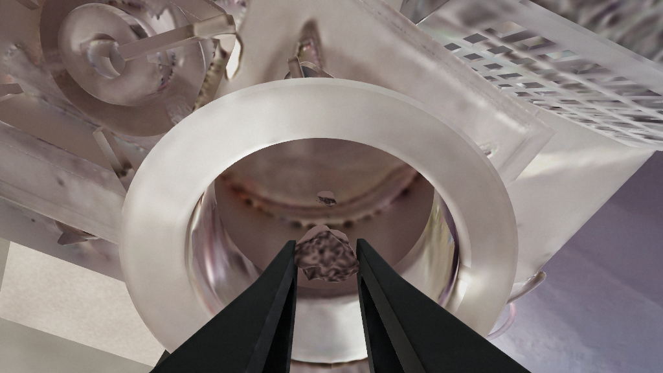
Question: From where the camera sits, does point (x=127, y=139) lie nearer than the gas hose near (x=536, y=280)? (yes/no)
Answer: Yes

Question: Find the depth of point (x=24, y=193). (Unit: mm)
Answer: Around 249 millimetres

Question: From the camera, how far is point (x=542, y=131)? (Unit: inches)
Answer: Around 9.4 inches

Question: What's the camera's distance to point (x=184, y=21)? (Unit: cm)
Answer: Around 23.4 centimetres

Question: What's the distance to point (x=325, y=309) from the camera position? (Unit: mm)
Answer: Around 205 millimetres

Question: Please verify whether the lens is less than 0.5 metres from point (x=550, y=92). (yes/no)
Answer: Yes

